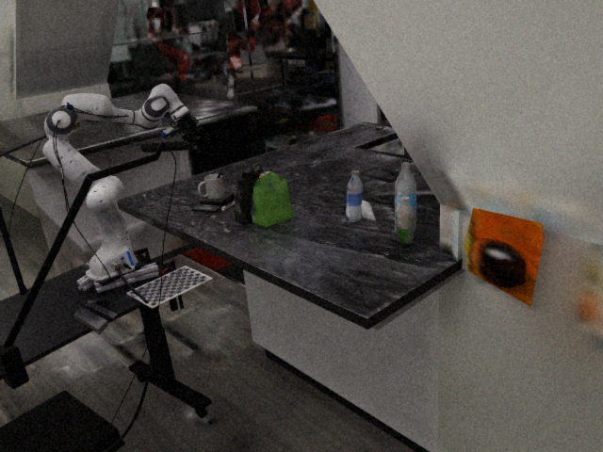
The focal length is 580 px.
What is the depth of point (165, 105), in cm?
249.8
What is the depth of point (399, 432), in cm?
263.2
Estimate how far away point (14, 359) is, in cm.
193.0
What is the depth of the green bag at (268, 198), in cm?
239.0
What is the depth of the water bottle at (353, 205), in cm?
238.3
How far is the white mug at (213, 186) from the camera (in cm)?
256.5
